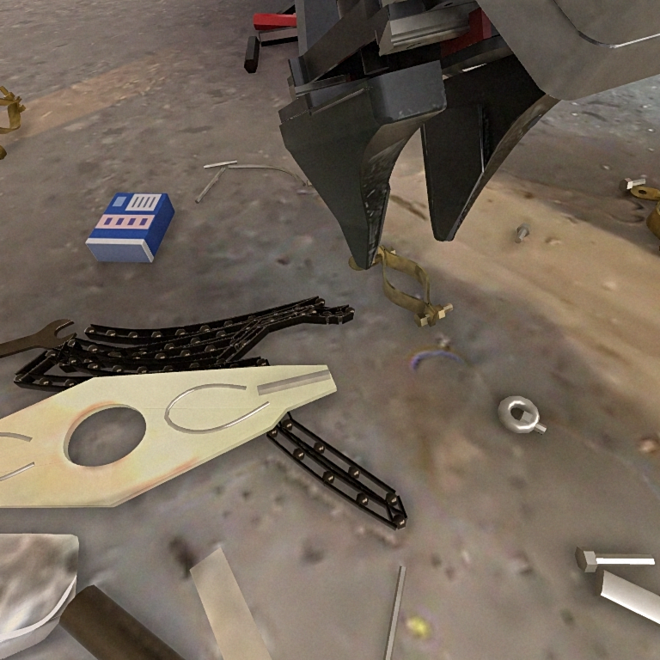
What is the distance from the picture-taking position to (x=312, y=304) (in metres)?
0.25

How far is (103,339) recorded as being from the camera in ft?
0.79

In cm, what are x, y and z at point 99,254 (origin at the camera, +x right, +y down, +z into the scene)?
(-15.9, -5.2, 28.2)

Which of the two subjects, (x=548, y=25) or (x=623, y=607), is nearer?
(x=548, y=25)

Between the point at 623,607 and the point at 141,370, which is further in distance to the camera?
the point at 141,370

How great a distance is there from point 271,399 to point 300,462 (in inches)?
1.36

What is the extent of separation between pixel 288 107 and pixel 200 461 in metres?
0.16

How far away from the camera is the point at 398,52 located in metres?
0.15

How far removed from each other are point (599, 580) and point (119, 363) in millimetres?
247

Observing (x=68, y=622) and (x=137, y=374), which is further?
(x=137, y=374)

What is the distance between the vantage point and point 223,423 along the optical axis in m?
0.20

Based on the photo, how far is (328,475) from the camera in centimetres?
18.6

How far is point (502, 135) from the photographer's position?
17.2 centimetres

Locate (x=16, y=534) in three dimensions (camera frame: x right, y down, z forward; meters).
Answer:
(-0.136, 0.089, 0.178)

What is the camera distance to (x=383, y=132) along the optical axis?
122 mm

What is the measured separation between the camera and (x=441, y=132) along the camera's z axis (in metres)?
0.20

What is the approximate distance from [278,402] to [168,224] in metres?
0.18
